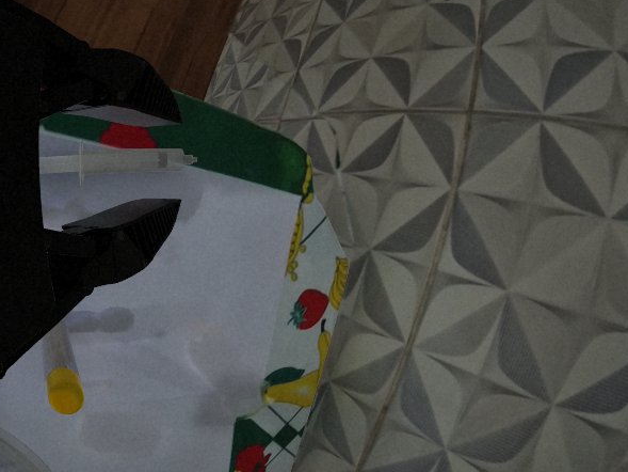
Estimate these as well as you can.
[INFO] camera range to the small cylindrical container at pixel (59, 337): 167 mm
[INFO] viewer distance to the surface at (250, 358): 337 mm
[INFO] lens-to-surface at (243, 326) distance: 323 mm
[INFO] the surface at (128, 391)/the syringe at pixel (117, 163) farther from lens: the surface at (128, 391)
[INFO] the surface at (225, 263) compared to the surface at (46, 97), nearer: the surface at (46, 97)
